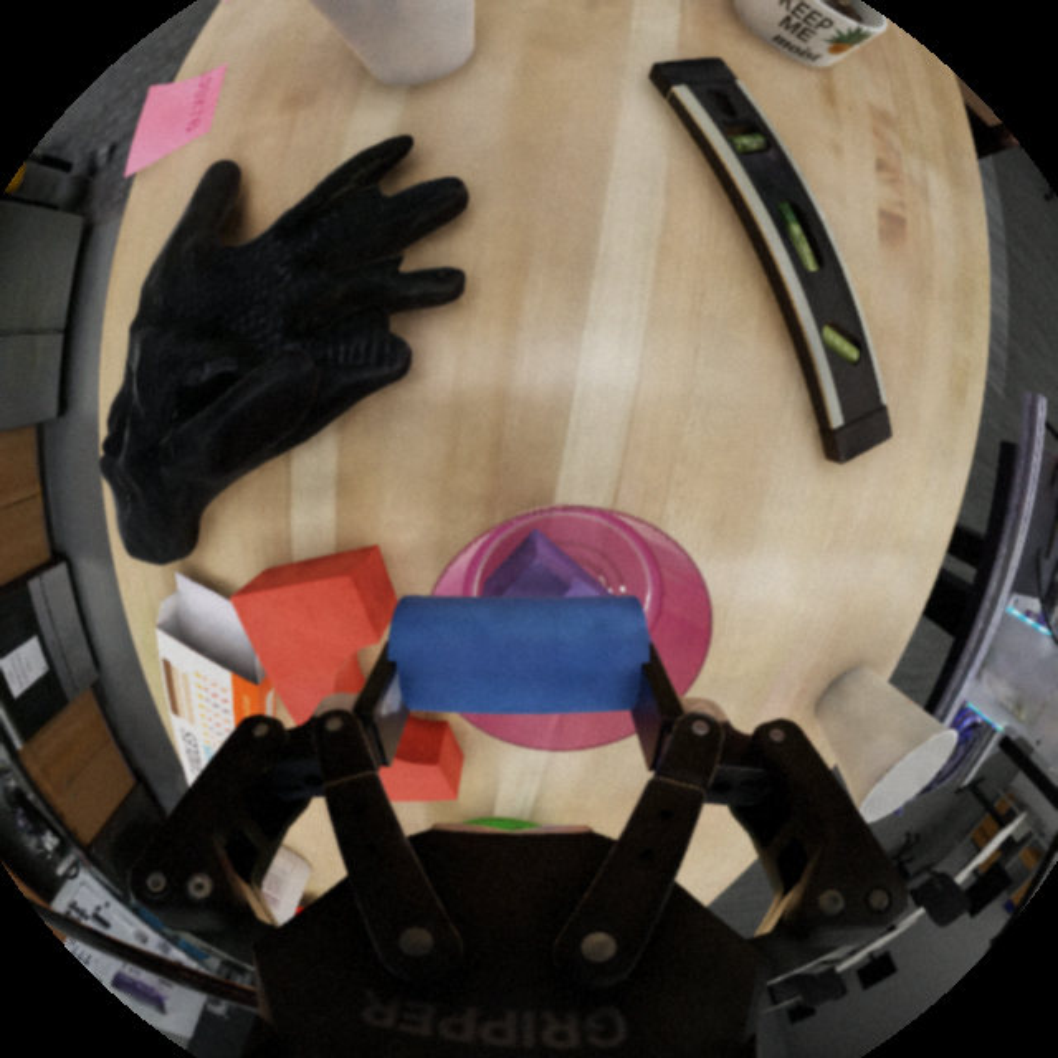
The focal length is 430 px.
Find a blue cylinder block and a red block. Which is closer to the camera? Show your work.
Blue cylinder block: pixel (483, 657), depth ~ 11.6 cm
Red block: pixel (288, 622), depth ~ 17.6 cm
Compare the depths: 11.6 < 17.6
Answer: blue cylinder block
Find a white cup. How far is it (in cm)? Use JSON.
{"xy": [870, 759], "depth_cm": 16.7}
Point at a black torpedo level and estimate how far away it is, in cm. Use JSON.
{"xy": [772, 223], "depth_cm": 13.6}
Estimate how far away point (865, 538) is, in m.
0.20
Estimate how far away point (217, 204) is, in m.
0.12
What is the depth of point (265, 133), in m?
0.13
